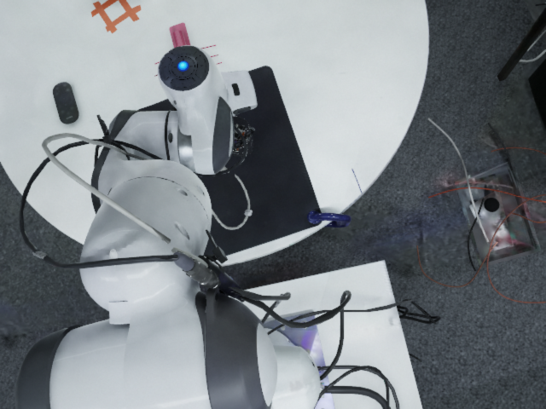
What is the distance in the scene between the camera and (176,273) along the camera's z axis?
1.349 feet

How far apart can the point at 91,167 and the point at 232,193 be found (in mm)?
373

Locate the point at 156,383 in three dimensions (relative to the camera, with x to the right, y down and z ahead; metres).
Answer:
(-0.088, 0.134, 0.369)

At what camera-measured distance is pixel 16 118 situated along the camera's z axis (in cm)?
129.7

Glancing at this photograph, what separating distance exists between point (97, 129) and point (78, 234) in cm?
27.4

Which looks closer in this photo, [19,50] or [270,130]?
[270,130]

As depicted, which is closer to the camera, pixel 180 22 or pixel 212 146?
pixel 212 146

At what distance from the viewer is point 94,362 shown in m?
0.383

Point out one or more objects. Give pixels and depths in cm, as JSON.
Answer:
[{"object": "black oblong case", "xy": [64, 104], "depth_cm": 127.9}, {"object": "blue curved tube", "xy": [315, 218], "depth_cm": 111.8}]

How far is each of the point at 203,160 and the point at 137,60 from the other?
0.721 m

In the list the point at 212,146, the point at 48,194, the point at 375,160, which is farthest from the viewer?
the point at 48,194

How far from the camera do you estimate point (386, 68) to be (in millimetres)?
1206

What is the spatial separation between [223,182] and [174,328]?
0.819m

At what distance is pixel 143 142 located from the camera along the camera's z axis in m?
0.686

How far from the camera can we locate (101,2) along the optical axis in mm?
1341

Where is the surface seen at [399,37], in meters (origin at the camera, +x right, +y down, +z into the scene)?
(0.315, -0.417, 1.219)

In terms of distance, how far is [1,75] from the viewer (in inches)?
52.37

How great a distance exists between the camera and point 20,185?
125.5cm
